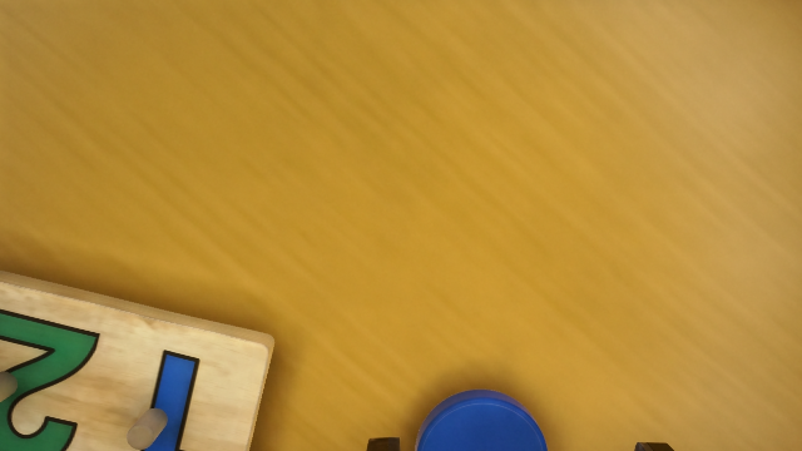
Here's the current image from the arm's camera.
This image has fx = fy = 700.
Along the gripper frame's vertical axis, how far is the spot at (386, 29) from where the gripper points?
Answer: The up/down move of the end effector in its own frame that lines it up with the spot at (386, 29) is 107 mm up.
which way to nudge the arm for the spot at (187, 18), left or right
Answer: I'd say left.
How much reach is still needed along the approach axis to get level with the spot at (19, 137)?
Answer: 43 mm ahead.
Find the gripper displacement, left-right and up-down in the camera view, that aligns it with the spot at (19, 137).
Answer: Needs 130 mm to the left and 78 mm up to point at the spot at (19, 137).
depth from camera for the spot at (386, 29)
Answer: Estimated at 191 mm.
